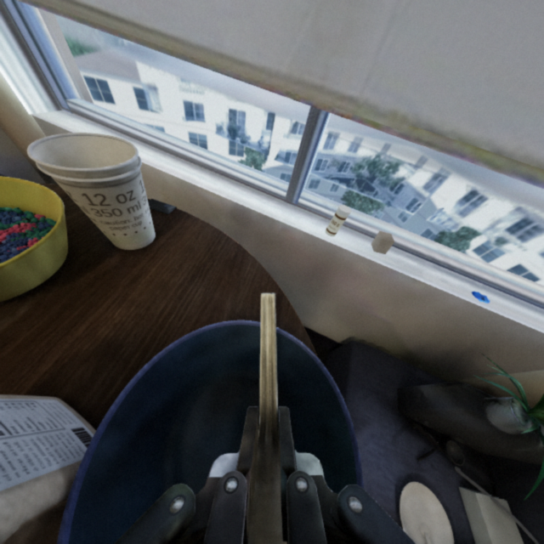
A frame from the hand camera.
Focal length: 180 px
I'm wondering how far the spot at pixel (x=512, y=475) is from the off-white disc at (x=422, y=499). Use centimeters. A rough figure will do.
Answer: roughly 37 cm
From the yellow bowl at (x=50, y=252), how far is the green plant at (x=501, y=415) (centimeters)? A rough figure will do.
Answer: roughly 108 cm
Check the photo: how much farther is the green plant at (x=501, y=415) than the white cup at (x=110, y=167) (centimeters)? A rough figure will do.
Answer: roughly 35 cm
